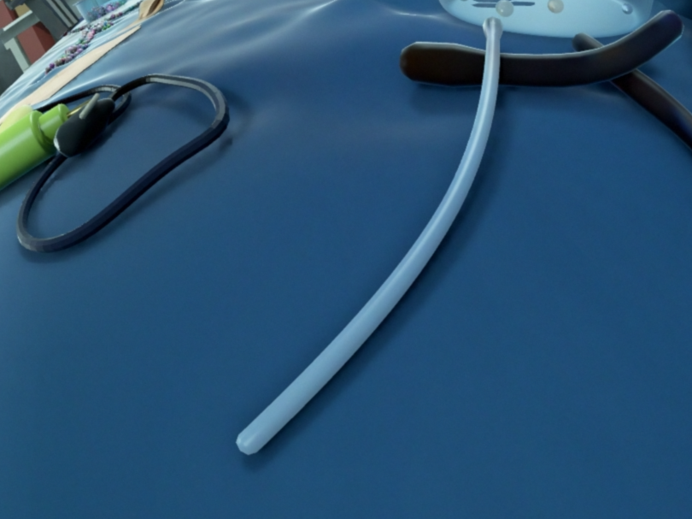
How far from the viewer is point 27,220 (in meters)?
0.151

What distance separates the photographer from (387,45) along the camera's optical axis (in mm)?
161

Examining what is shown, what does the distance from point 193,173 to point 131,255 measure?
3.7 centimetres

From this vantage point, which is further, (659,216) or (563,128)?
(563,128)

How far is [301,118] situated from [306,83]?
27 millimetres

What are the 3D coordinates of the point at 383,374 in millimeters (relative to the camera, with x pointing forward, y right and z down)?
(72, 6, 20)

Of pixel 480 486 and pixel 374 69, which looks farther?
pixel 374 69

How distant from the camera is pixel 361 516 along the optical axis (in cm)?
5.7

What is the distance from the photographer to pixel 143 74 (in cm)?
24.0

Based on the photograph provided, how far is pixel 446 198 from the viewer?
0.087 meters

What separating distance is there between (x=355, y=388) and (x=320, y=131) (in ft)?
0.290

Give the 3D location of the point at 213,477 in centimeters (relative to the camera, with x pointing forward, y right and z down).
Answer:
(6.5, -2.3, 3.8)

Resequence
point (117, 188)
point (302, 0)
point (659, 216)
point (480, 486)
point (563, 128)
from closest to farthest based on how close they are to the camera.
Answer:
1. point (480, 486)
2. point (659, 216)
3. point (563, 128)
4. point (117, 188)
5. point (302, 0)

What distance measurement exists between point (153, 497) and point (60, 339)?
0.186ft

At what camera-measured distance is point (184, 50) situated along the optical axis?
252 mm

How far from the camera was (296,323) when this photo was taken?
8.2cm

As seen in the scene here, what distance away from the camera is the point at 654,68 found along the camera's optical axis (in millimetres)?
127
